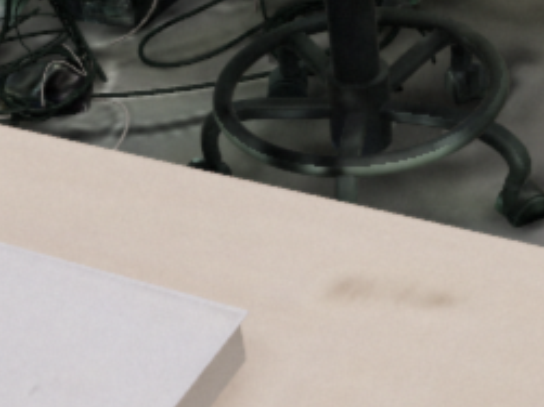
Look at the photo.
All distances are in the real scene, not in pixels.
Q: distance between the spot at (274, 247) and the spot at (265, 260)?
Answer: 0.8 cm.
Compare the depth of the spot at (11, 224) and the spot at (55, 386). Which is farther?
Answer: The spot at (11, 224).
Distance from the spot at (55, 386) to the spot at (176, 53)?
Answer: 147.1 cm.
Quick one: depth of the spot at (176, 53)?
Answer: 182.9 cm.
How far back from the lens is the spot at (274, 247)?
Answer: 46.2 cm.
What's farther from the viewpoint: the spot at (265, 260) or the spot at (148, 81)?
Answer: The spot at (148, 81).
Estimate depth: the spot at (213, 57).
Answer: 180.6 cm.
